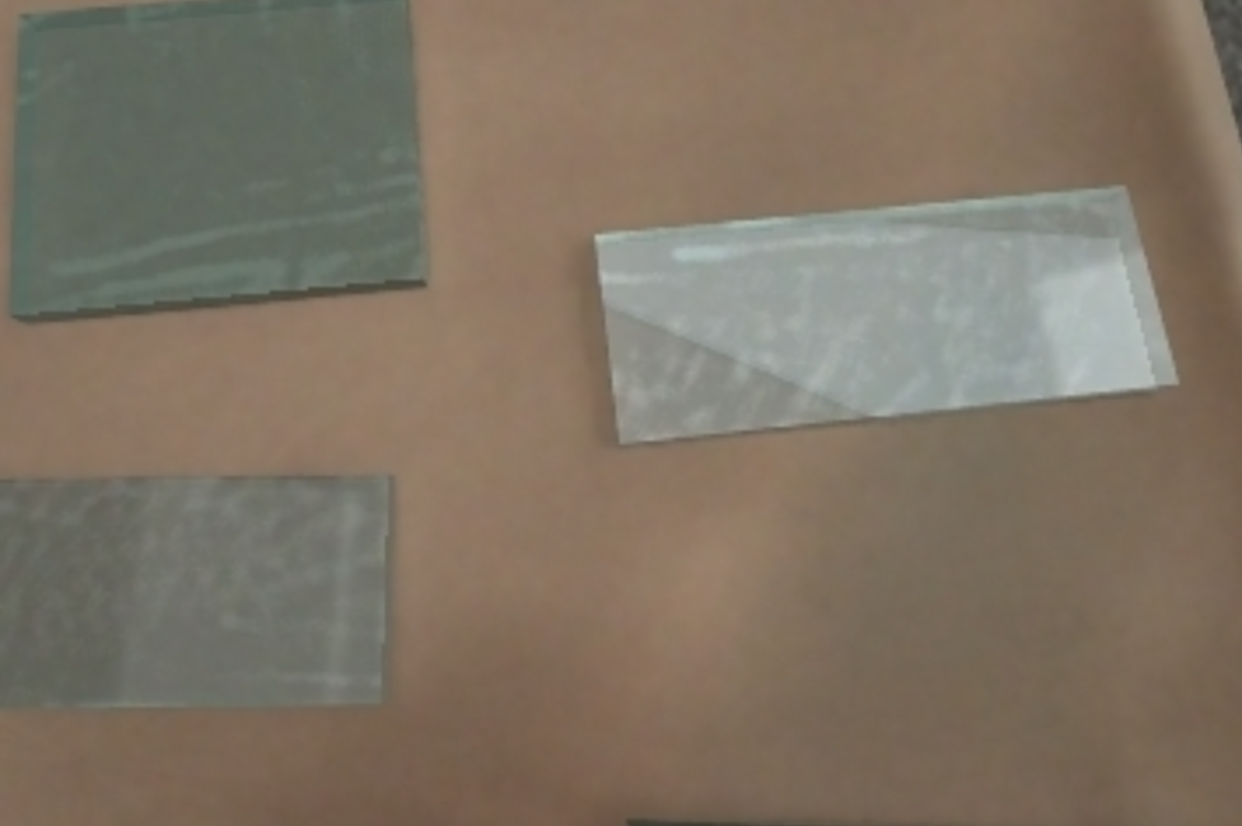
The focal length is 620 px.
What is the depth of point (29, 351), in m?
0.083
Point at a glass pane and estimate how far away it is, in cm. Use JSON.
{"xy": [204, 197], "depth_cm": 8.3}
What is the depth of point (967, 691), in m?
0.077
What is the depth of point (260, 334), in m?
0.083
